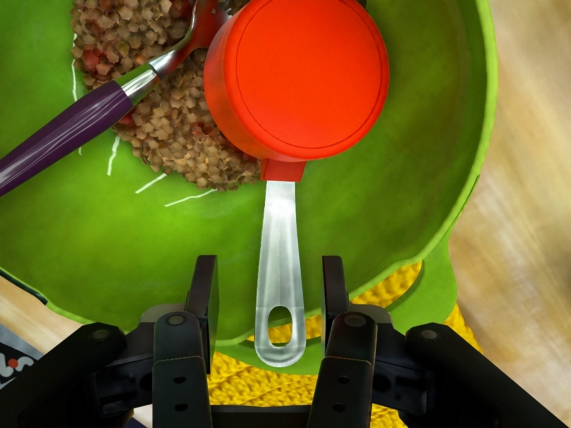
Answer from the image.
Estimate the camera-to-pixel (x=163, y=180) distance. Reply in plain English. In this image, the depth of pixel (x=163, y=180) is roughly 275 millimetres.
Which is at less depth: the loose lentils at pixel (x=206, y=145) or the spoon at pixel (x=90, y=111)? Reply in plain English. When the loose lentils at pixel (x=206, y=145) and the spoon at pixel (x=90, y=111) are compared by distance to the camera, the closer is the spoon.
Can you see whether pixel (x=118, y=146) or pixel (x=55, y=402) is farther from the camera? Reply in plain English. In terms of distance to the camera, between pixel (x=118, y=146) and pixel (x=55, y=402) the larger belongs to pixel (x=118, y=146).
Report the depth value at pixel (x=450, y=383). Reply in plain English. The distance from the camera to pixel (x=450, y=383) is 144 millimetres.
